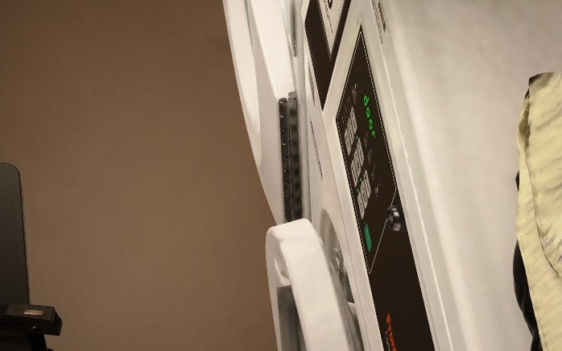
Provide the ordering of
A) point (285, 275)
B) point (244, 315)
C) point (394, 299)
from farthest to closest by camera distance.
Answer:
1. point (244, 315)
2. point (285, 275)
3. point (394, 299)

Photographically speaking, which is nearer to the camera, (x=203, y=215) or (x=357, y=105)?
(x=357, y=105)

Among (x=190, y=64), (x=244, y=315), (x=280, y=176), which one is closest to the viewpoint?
(x=280, y=176)

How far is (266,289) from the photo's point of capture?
3.091m

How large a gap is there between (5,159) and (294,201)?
0.821 metres

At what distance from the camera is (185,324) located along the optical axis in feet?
10.055

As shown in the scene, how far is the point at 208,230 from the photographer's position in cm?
315.0

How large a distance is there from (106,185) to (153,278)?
0.169 meters

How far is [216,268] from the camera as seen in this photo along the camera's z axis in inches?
122.59

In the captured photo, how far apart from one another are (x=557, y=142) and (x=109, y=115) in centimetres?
165.9

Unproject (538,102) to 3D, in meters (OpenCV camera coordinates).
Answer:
(0.188, -0.053, 1.705)

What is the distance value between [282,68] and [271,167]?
0.549 feet

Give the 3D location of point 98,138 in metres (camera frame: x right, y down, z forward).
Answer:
(-0.254, -0.051, 3.249)

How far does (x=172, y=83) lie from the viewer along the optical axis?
3.301m

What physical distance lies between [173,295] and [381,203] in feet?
3.937

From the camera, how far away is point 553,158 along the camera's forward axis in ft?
5.490

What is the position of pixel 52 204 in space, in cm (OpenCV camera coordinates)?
(-31.2, 4.0, 318.6)

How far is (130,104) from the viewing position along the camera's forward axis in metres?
3.282

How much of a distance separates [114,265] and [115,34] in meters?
0.400

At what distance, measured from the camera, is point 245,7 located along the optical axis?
9.388 ft

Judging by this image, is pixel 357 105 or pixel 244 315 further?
pixel 244 315

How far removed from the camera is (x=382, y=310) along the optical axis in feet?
6.335

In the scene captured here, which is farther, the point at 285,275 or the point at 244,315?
the point at 244,315
